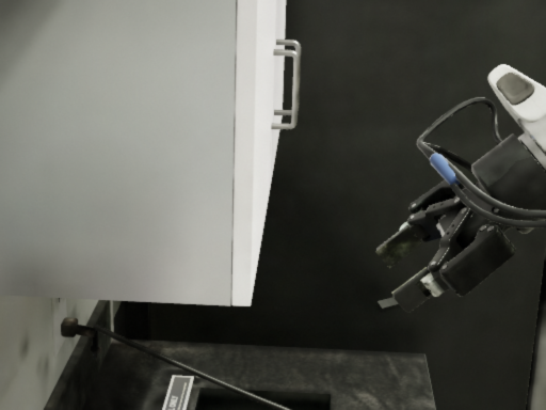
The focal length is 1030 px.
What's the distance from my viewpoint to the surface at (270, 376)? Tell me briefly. 1.85 meters.
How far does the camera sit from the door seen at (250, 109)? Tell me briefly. 0.96 meters from the camera.
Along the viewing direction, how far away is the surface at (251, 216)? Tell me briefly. Approximately 1.00 meters.
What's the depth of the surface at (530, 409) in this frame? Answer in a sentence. It's roughly 2.06 meters from the lens.
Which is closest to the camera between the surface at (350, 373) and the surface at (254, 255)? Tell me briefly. The surface at (254, 255), it seems.
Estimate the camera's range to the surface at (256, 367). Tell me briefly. Close to 1.88 meters.
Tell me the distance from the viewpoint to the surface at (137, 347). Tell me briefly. 1.59 meters.
